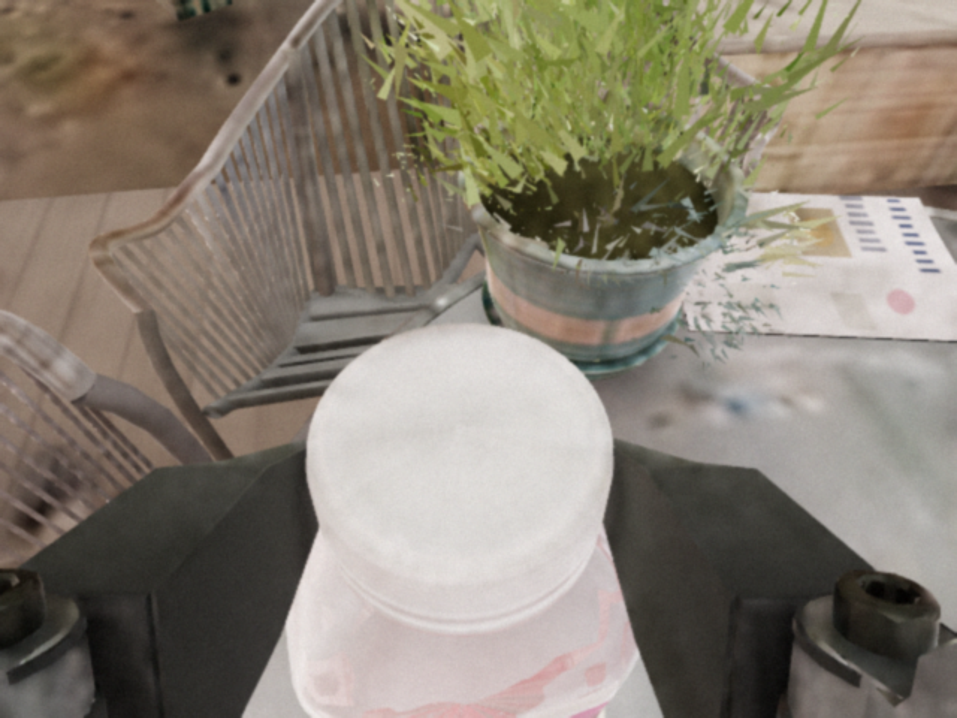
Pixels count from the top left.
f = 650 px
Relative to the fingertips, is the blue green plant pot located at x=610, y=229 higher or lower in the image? Higher.
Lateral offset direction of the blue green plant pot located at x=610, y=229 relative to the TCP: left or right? Right.
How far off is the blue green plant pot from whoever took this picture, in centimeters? ~36.0 cm.
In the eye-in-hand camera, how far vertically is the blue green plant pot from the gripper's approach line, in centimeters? Up by 3.0 cm.
